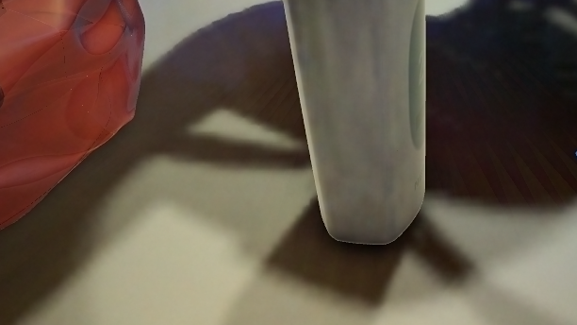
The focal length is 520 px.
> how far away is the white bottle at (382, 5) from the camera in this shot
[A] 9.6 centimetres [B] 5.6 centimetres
A
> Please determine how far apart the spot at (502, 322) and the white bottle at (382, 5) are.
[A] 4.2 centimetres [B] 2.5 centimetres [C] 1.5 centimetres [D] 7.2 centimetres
D
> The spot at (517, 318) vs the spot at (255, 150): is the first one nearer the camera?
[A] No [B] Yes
B
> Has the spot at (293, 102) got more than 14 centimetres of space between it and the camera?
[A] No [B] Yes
B
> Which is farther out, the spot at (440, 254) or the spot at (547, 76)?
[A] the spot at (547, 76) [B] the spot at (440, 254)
A
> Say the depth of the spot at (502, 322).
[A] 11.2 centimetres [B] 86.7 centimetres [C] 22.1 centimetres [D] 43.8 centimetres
A
